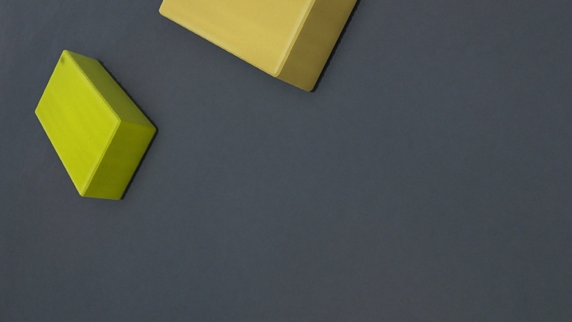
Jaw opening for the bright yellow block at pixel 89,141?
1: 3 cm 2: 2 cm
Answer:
1
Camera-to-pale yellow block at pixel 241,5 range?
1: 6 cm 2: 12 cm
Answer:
2
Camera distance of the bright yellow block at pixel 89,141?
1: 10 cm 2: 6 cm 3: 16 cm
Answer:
3
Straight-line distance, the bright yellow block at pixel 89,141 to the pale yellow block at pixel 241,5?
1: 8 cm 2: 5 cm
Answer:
1
